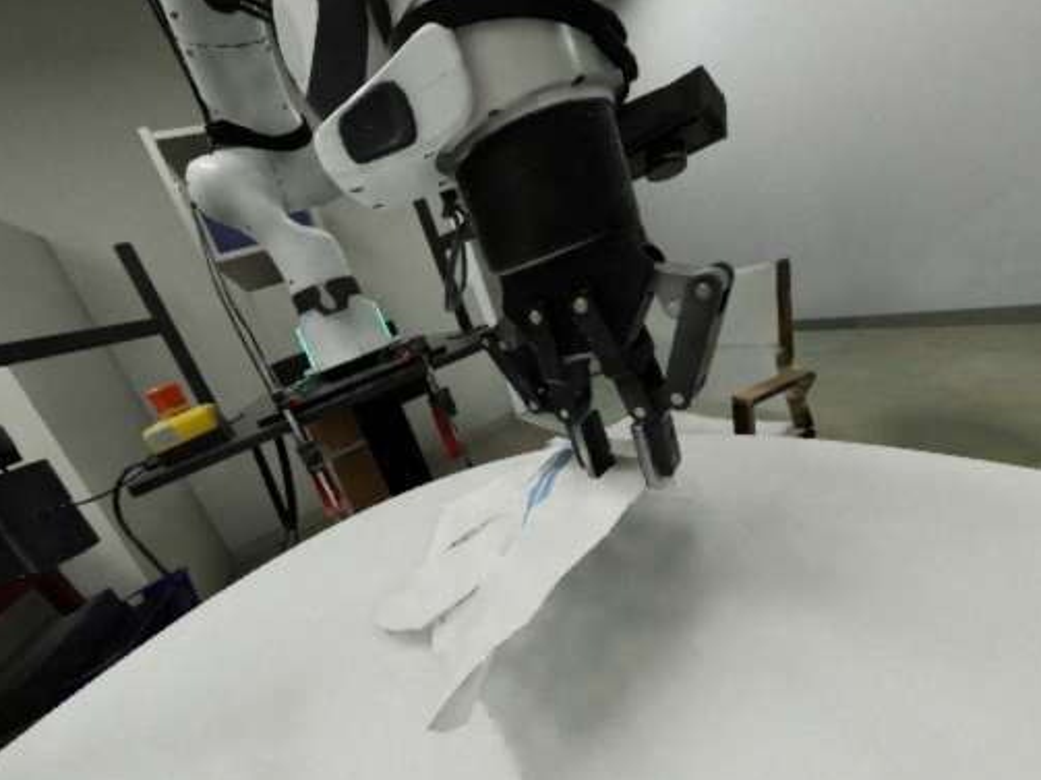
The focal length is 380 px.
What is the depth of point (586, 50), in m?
0.136
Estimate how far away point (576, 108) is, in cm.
14.3
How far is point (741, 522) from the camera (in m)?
0.287
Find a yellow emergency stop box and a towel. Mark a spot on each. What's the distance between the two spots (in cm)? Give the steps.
Yellow emergency stop box: at (201, 427), depth ≈ 52.3 cm
Towel: at (497, 594), depth ≈ 17.7 cm
Difference in the image plane ≈ 39.7 cm
Depth difference = 52.3 − 17.7 = 34.6 cm
Straight-line distance = √(difference in the image plane² + depth difference²) = √(39.7² + 34.6²) = 52.7 cm
